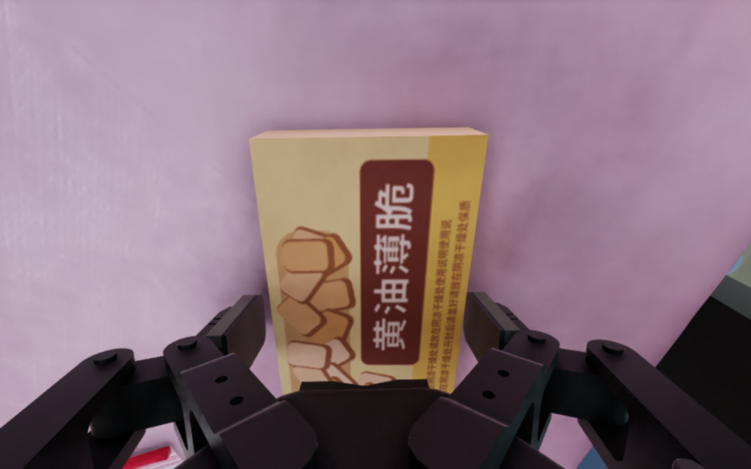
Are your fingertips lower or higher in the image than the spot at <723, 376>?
The fingertips are higher in the image.
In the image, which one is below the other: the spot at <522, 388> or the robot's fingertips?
The spot at <522, 388> appears below the robot's fingertips in the image.
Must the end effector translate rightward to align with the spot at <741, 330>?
yep
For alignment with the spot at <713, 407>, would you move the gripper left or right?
Right, I think.
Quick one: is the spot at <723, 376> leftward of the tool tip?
nope
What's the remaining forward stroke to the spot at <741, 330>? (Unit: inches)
2.8 in forward.
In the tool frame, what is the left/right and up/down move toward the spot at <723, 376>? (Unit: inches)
You'd move 10.1 in right and 3.4 in down.
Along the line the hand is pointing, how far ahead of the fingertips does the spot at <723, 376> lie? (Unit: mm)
About 68 mm, forward only.
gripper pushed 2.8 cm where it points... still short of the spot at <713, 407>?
yep
